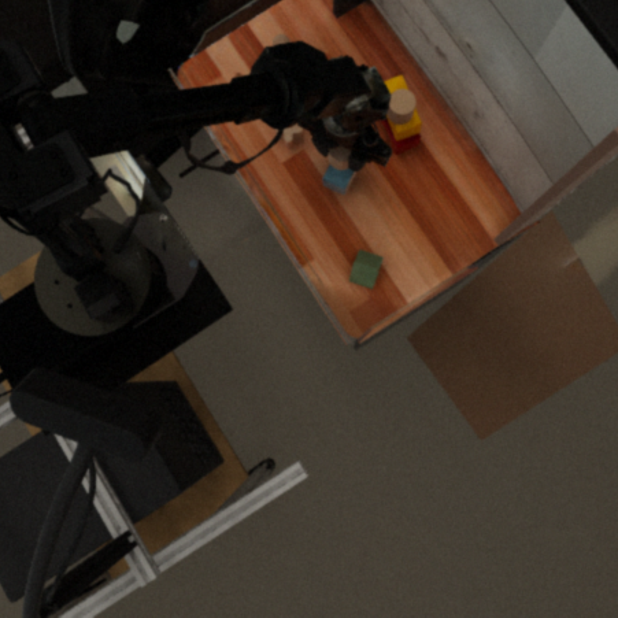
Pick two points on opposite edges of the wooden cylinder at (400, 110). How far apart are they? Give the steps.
Physical span: about 3.7 cm
Opposite edges: (398, 124), (405, 89)
Span in the image = sqrt((405 - 398)^2 + (124 - 89)^2) = 36 px
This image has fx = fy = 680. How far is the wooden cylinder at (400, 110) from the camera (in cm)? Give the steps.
Depth = focal length * physical span / span in the image = 680 * 3.7 / 36 = 69.9 cm
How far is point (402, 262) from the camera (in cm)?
78.2
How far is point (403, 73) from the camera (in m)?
0.809
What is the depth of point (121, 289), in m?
0.648
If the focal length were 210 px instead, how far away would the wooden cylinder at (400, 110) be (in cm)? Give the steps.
Depth = focal length * physical span / span in the image = 210 * 3.7 / 36 = 21.6 cm
